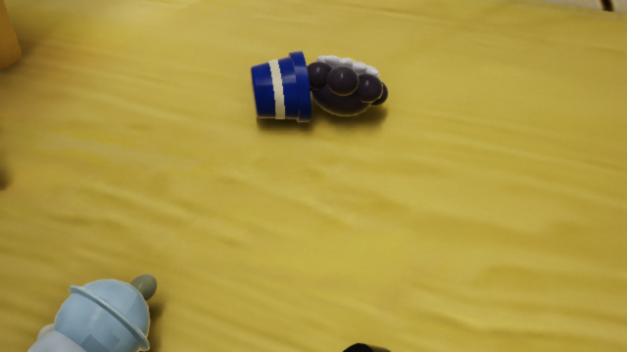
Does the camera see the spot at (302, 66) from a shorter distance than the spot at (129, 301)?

nope

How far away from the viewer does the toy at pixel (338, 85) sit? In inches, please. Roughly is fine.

8

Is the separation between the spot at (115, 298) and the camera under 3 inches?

nope

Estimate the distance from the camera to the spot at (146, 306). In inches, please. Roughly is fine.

6

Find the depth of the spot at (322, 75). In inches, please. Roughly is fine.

8

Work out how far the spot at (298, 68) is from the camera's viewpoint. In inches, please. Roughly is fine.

8

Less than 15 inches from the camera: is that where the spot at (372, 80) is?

yep

